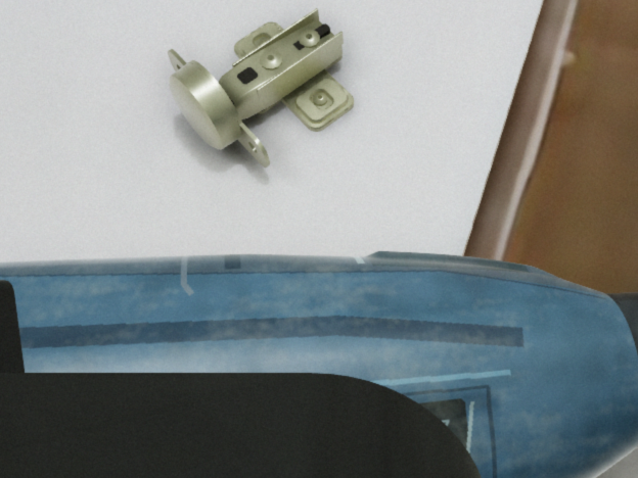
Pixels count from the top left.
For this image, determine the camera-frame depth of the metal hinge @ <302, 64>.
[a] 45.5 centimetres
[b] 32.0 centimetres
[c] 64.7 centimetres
[b] 32.0 centimetres
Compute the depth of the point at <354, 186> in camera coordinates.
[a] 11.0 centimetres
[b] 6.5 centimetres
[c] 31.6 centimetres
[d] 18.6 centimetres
[c] 31.6 centimetres
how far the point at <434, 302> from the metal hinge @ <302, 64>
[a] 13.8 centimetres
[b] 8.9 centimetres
[a] 13.8 centimetres
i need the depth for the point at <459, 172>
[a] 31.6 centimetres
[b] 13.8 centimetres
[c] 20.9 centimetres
[a] 31.6 centimetres
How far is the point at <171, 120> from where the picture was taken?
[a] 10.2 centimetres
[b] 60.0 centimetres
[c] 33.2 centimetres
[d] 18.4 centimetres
[c] 33.2 centimetres
